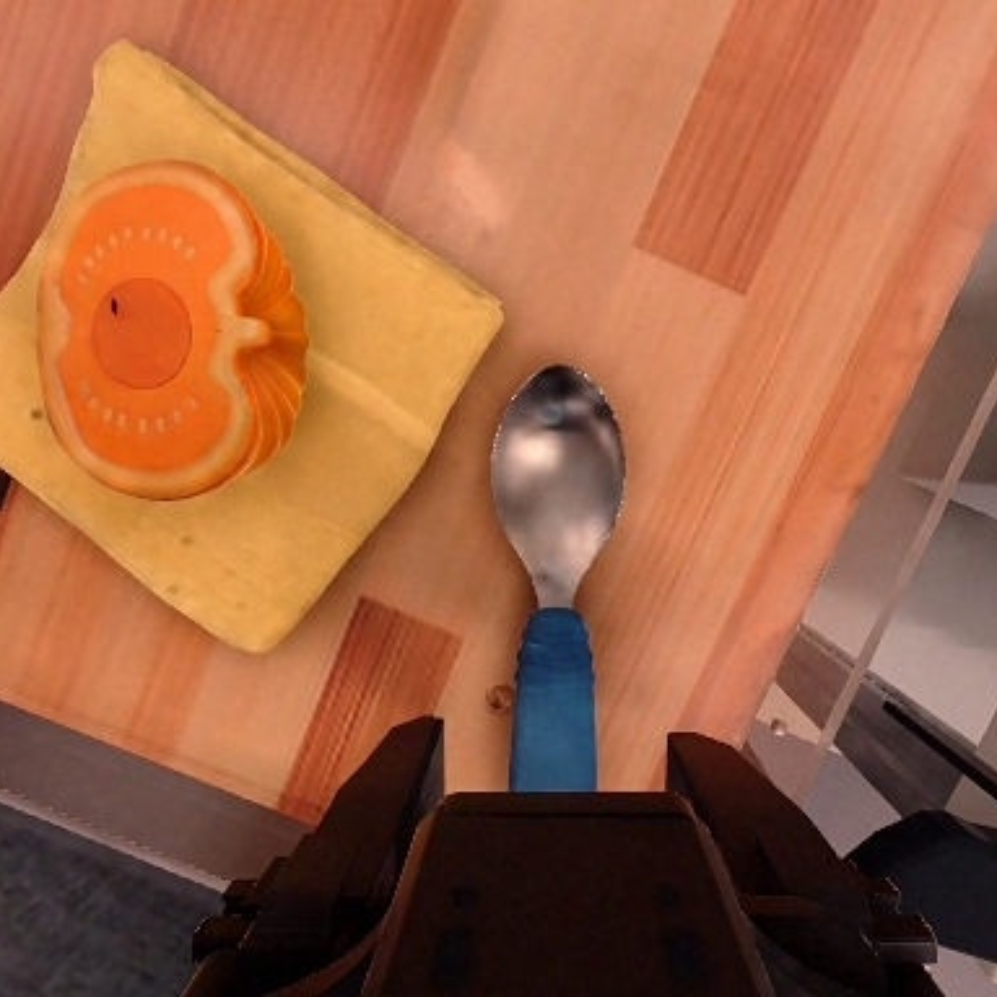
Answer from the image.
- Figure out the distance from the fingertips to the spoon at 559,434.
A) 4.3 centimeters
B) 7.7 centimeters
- B)
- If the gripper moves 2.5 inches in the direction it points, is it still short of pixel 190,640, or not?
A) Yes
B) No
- B)
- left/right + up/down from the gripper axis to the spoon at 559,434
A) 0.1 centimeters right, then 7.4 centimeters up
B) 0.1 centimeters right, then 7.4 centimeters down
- A)
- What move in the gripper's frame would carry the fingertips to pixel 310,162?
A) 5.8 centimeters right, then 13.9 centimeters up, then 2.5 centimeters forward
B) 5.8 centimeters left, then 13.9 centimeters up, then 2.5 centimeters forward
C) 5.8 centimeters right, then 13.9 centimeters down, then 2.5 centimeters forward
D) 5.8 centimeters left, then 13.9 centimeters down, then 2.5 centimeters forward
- B)
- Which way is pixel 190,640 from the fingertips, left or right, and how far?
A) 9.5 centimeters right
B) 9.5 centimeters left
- B)
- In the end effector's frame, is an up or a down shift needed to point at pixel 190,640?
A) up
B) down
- A)
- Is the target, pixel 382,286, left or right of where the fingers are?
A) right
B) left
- B)
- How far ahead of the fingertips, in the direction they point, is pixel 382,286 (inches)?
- 0.7 inches.
